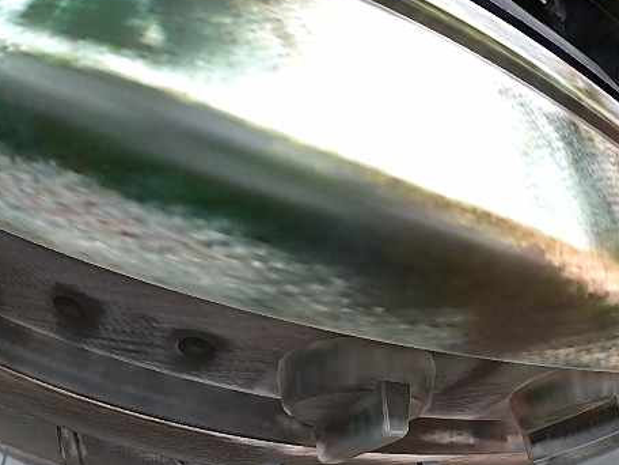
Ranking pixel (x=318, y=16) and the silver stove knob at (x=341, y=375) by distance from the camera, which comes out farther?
The silver stove knob at (x=341, y=375)
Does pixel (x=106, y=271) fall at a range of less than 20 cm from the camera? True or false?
True
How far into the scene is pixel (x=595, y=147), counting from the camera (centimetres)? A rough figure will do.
Roughly 10 cm
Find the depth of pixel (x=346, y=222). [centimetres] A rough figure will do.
Roughly 7 cm
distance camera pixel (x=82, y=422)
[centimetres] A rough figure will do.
Roughly 20 cm
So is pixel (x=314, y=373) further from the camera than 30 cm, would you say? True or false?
False
